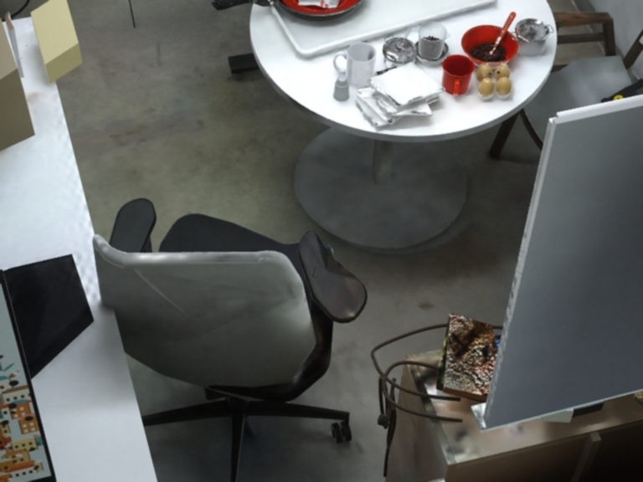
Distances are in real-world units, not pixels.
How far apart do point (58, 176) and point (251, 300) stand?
756 mm

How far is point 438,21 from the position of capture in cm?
395.3

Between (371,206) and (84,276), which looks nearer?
(84,276)

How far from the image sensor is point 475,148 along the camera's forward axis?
461.0cm

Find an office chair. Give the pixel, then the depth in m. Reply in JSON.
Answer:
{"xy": [184, 322], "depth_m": 3.207}

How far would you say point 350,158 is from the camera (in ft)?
14.908

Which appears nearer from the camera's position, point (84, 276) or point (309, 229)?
point (84, 276)

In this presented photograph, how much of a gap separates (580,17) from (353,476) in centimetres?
159.6

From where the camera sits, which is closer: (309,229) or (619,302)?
(619,302)

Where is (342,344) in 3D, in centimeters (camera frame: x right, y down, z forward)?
(6.3, 31.7, 408.0)

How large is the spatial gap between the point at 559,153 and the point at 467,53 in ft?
5.731

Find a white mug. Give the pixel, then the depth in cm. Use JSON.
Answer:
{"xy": [362, 67], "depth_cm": 370.8}

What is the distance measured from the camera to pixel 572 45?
4.951 m

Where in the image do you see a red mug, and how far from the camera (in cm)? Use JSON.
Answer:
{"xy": [461, 73], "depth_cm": 379.0}

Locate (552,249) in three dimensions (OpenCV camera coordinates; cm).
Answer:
(39.8, 1.5, 228.8)

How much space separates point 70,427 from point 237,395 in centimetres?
54.5

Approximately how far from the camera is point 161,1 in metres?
5.048

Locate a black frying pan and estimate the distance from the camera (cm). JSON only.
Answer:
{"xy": [311, 18], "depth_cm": 389.2}

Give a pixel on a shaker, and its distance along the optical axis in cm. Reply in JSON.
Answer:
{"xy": [340, 83], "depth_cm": 368.8}

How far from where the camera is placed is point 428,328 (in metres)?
3.265

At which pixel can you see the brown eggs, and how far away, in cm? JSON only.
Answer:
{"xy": [489, 77], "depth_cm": 370.8}

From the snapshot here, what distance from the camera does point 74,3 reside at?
5.027m

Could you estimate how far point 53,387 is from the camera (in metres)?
3.102
